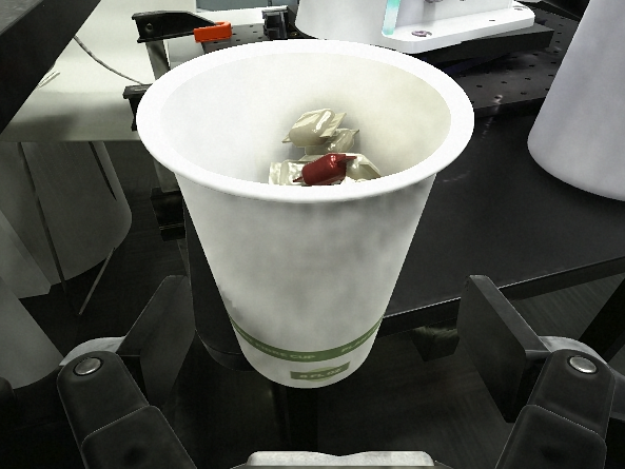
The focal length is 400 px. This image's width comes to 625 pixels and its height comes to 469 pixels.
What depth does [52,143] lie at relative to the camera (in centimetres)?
116.1

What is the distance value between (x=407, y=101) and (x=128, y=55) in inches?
47.24

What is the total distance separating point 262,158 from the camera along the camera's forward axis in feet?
0.532

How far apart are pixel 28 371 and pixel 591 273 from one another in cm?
86.5

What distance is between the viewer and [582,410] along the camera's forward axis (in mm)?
71

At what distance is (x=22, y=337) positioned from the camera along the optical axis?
72.2cm

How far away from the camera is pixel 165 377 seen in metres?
0.105

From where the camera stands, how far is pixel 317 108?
15.4cm

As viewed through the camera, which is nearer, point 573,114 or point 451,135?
point 451,135

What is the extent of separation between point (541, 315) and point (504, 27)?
114.8 centimetres

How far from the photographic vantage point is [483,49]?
1.141 ft

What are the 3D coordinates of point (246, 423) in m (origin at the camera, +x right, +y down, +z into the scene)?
(-0.168, 0.479, 1.027)

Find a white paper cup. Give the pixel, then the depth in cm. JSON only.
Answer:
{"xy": [261, 156], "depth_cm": 16.1}

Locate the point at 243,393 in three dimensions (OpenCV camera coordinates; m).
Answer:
(-0.184, 0.427, 1.084)

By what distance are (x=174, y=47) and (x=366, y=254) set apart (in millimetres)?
479

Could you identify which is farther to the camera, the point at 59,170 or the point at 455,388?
the point at 59,170

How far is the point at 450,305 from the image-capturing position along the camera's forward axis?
0.642 ft
